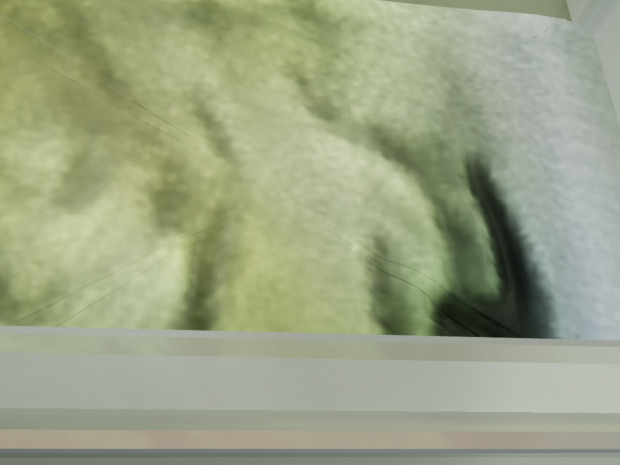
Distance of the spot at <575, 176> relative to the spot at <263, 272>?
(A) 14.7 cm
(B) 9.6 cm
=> B
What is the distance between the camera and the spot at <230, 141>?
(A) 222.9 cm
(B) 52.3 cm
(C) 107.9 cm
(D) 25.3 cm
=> D
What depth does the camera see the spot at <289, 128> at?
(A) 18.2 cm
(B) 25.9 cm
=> B
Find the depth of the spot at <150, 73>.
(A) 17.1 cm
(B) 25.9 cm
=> B
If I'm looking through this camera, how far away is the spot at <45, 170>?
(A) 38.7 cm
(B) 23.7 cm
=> B
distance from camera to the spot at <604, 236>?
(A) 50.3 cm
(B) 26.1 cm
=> B
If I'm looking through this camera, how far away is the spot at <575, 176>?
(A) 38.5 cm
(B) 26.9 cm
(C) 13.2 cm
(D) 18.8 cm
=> B
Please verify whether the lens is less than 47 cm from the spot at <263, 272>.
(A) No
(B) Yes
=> B
